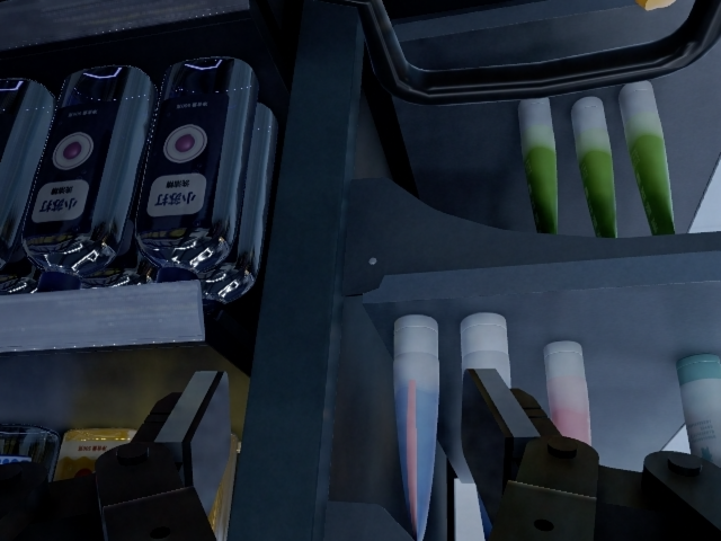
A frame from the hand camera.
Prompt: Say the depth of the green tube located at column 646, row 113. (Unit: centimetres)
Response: 60.3 cm.

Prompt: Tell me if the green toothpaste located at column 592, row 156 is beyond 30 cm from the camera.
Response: Yes

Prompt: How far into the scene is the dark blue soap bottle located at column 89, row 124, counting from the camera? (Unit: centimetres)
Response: Depth: 59.2 cm.

